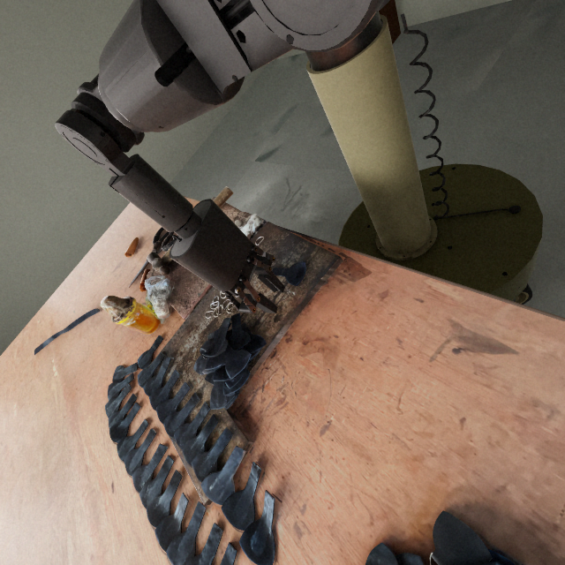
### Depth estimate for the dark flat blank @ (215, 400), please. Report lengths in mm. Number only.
522

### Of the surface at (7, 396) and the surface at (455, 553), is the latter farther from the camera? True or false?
False.

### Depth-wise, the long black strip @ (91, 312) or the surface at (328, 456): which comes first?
surface at (328, 456)

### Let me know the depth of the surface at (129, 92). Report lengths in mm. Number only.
196

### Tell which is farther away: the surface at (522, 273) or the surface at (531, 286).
surface at (531, 286)

